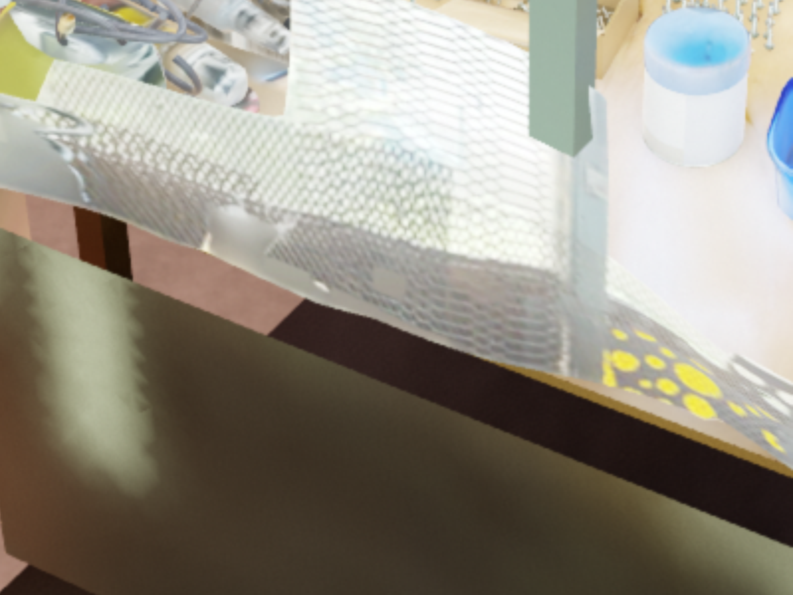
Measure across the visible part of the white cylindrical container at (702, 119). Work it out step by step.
Real size ≈ 12.8 cm
Endpoints: (642, 116), (745, 122)
Size in the image = √((745 - 642)² + (122 - 116)²) = 103 px
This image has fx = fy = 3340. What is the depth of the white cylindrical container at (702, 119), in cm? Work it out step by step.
Distance from the camera = focal length · real size / size in the image = 3340 · 12.8 / 103 = 415.1 cm
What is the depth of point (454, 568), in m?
4.211
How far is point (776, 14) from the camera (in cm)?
443.9
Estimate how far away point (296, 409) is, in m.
4.191
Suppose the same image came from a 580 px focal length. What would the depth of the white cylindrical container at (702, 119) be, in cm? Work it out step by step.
Distance from the camera = focal length · real size / size in the image = 580 · 12.8 / 103 = 72.1 cm
